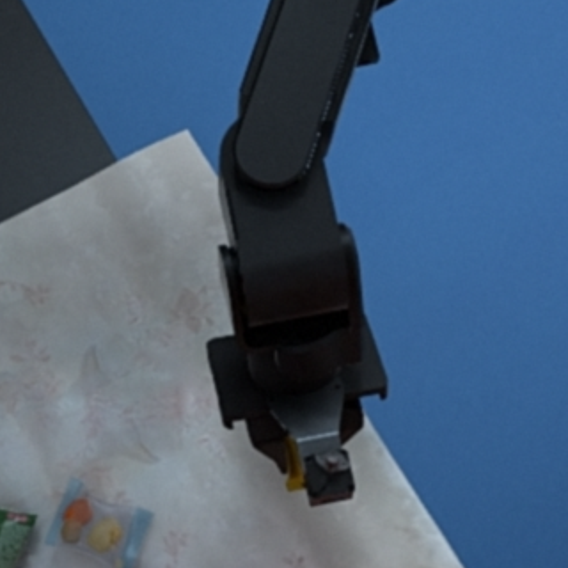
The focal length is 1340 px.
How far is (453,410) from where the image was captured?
1593 mm

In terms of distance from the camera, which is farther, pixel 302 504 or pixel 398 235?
pixel 398 235

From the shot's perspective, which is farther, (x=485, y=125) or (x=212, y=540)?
(x=485, y=125)

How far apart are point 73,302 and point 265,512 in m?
0.216

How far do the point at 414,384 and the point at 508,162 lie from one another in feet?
1.067

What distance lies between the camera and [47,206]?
1.036m

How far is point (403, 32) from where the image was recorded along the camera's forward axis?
1.800m

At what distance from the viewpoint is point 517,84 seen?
5.821 feet

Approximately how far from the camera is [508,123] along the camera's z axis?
175.1 centimetres

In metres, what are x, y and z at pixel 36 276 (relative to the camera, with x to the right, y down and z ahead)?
(-0.188, -0.006, 1.013)

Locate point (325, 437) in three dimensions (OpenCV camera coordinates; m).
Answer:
(0.024, 0.089, 0.774)

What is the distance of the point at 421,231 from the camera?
66.39 inches

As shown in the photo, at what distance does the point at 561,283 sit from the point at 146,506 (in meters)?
0.856

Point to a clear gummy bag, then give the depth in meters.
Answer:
[123, 542], 0.920 meters

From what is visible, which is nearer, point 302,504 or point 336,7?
point 336,7

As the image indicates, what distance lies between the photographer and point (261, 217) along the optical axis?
73.9 centimetres

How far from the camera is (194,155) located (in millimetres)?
1056

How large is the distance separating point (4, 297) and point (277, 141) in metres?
0.349
